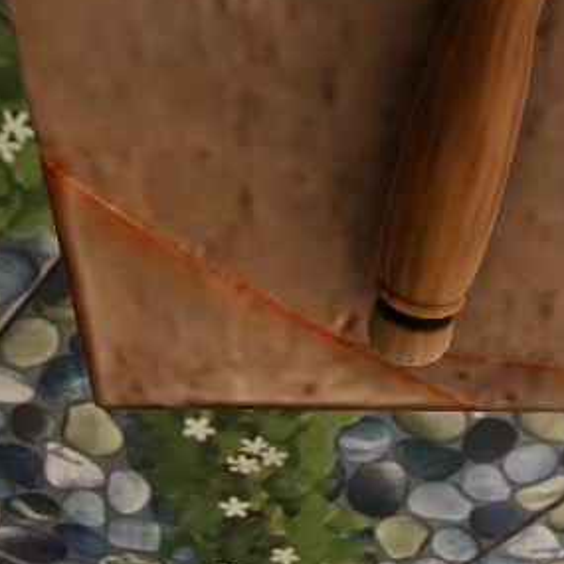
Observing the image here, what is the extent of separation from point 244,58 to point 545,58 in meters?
0.057

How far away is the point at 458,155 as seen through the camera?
211 mm

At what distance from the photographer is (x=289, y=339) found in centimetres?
26.6

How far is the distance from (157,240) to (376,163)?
2.01 inches

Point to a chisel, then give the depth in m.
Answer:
(481, 56), 0.202 m

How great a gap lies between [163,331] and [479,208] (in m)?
0.086

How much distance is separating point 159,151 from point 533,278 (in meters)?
0.085

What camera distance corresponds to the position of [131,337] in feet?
0.883

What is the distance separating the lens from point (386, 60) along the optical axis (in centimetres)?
22.3

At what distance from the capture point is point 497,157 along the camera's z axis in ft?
0.697

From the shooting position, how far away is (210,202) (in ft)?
0.804

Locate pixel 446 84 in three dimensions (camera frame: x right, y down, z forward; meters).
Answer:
(0.029, -0.035, 0.207)

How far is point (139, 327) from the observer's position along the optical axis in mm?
267

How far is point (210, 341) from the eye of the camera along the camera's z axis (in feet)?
0.880

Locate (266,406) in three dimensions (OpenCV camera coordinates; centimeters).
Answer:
(-0.4, 3.1, 28.0)
